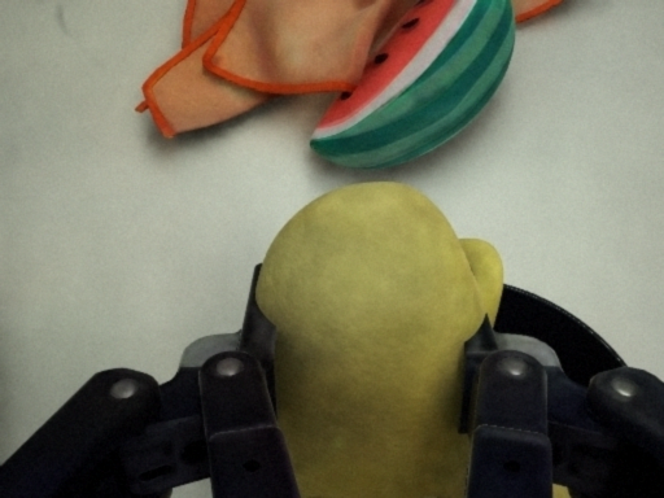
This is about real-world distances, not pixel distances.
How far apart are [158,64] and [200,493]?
22.4cm

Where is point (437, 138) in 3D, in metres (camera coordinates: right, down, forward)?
(0.047, -0.050, 0.329)

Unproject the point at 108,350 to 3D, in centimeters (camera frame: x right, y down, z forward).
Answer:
(-9.5, 4.3, 31.2)

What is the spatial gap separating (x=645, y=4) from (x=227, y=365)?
1.174 ft

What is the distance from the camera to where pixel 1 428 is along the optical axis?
0.297 metres

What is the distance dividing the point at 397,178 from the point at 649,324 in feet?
0.418

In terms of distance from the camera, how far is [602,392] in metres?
0.129

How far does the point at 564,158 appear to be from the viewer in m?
0.351

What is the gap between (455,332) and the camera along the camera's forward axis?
145 millimetres

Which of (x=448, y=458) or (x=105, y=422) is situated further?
(x=448, y=458)

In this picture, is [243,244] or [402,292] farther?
[243,244]

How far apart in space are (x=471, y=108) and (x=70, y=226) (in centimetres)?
19.2

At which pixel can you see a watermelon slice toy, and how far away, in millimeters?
(418, 65), 320 millimeters

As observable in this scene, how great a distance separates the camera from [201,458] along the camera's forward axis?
13.6 centimetres

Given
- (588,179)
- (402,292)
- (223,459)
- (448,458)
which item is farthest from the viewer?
(588,179)

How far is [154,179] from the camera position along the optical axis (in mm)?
354

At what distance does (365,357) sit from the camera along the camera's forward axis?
5.67 inches

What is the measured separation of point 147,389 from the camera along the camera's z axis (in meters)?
0.130
